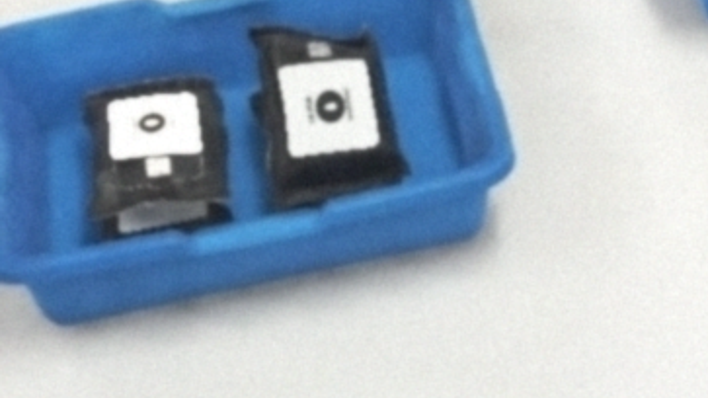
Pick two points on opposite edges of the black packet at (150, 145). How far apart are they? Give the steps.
Real span ≈ 8.6 cm
Opposite edges: (92, 154), (228, 134)
Apparent span = √((228 − 92)² + (154 − 134)²) = 137 px
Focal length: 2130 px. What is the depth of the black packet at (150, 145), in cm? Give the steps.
Distance = focal length × real span ÷ apparent span = 2130 × 8.6 ÷ 137 = 133.7 cm
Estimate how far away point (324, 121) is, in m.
1.322
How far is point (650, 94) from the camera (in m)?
1.403
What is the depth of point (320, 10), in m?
1.428
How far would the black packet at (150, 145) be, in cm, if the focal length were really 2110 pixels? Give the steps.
Distance = focal length × real span ÷ apparent span = 2110 × 8.6 ÷ 137 = 132.5 cm
